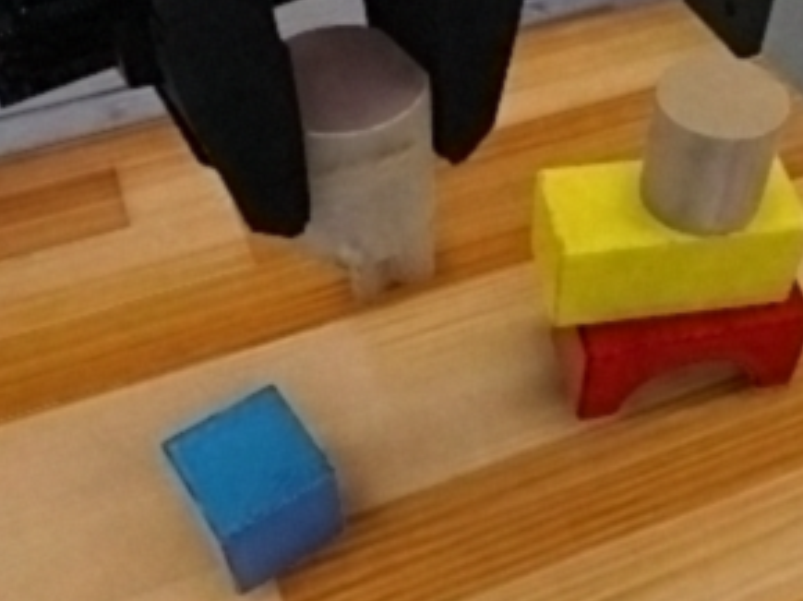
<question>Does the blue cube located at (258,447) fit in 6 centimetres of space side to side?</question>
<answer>Yes</answer>
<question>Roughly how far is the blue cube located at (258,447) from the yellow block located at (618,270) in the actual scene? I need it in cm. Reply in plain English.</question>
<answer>approx 9.2 centimetres</answer>
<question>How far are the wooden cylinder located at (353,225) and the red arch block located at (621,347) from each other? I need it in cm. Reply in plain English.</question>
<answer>The distance is about 9.9 centimetres.</answer>
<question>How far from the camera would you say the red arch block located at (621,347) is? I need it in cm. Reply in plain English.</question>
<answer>24.8 centimetres, roughly.</answer>
